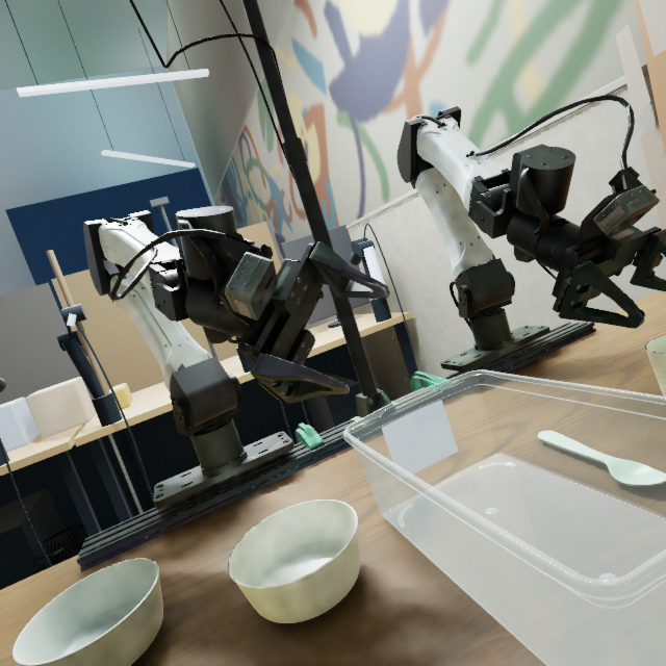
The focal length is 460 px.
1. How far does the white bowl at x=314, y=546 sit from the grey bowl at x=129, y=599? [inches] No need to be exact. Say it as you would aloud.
eight inches
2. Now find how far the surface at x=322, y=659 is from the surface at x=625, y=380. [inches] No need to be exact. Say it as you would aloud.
twenty-one inches
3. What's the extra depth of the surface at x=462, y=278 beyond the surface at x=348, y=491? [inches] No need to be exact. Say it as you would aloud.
nine inches
